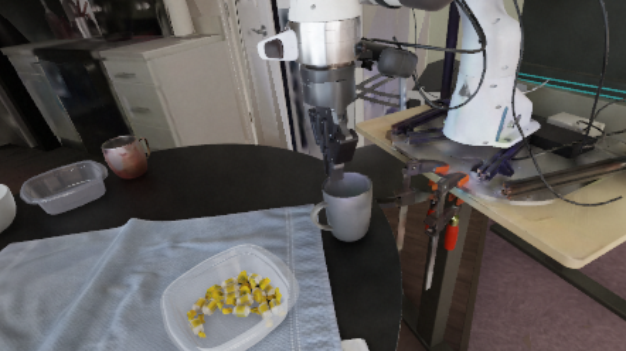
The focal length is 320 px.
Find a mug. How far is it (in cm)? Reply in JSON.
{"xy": [342, 208], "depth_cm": 55.3}
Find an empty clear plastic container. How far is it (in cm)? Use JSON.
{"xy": [63, 194], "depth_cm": 73.8}
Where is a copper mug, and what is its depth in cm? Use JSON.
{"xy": [131, 166], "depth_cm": 86.1}
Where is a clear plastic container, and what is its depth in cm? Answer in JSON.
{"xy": [223, 329], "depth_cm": 47.1}
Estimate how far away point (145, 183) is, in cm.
86.5
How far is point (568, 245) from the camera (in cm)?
52.7
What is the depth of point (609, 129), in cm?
77.5
